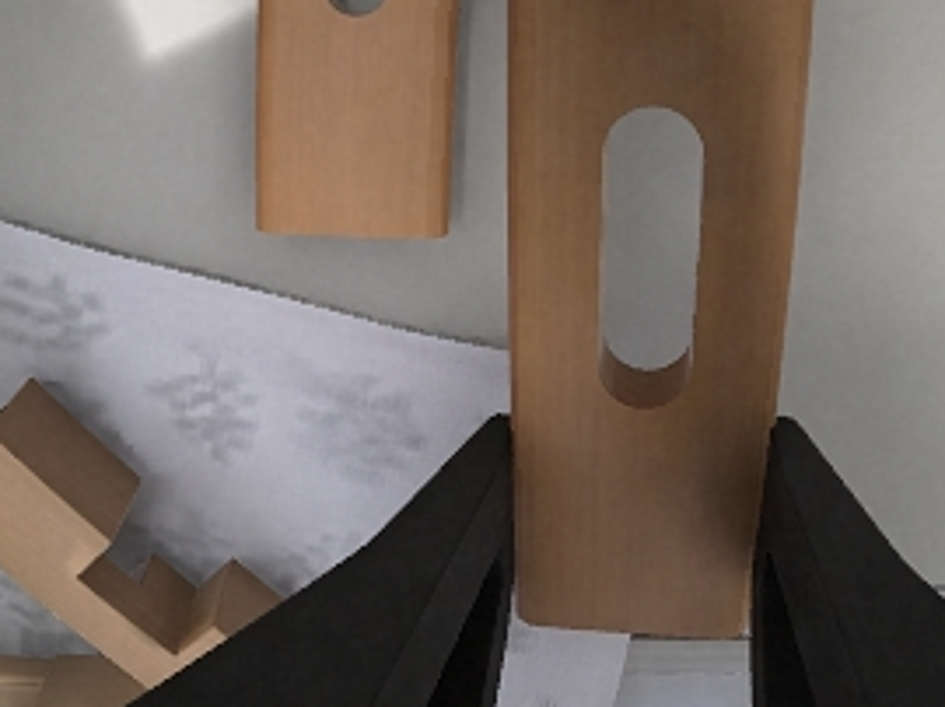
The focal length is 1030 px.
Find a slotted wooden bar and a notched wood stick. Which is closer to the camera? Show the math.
Slotted wooden bar: at (691, 22), depth ~ 8.7 cm
Notched wood stick: at (54, 512), depth ~ 13.2 cm
Comparison: 8.7 < 13.2
Closer: slotted wooden bar
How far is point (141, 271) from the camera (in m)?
0.144
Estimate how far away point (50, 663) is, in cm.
15.8
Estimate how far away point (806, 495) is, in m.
0.087
